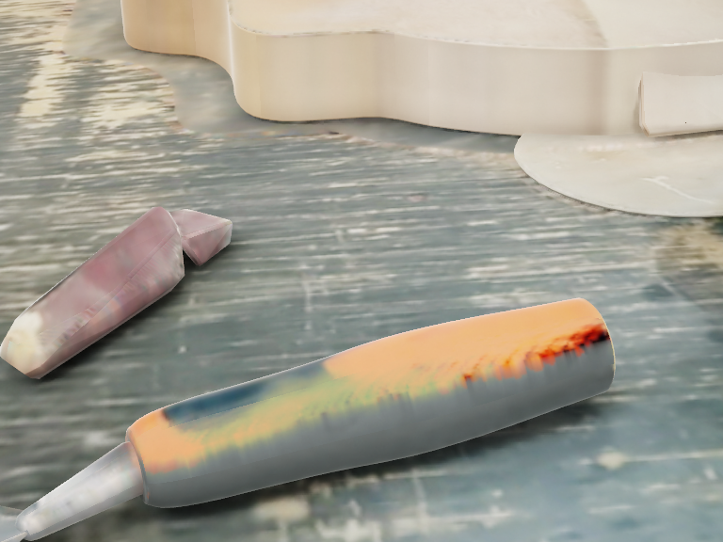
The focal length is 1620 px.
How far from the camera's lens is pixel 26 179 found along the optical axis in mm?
619

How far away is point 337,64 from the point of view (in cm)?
65.4

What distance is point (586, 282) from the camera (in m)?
0.522

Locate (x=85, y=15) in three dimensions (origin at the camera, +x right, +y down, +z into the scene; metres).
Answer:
(-0.139, -0.129, 0.816)

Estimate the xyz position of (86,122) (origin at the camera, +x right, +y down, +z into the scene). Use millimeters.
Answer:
(-115, -62, 674)

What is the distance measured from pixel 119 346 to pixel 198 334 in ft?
0.080

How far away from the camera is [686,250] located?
541 millimetres

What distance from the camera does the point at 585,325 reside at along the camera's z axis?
0.434 m

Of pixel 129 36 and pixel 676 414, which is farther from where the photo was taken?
pixel 129 36

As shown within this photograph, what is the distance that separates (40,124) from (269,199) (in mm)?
133

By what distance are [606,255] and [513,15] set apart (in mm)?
157

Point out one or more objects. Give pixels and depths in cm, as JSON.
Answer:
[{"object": "rolled sandpaper", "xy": [149, 256], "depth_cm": 51.7}]

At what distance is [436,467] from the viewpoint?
42.6 centimetres

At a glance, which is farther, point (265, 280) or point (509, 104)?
point (509, 104)

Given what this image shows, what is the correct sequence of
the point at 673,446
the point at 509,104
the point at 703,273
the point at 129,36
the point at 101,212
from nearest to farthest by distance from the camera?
the point at 673,446
the point at 703,273
the point at 101,212
the point at 509,104
the point at 129,36

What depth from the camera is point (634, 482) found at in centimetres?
41.6

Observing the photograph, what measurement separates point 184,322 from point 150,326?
11 millimetres

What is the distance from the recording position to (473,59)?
63.2cm
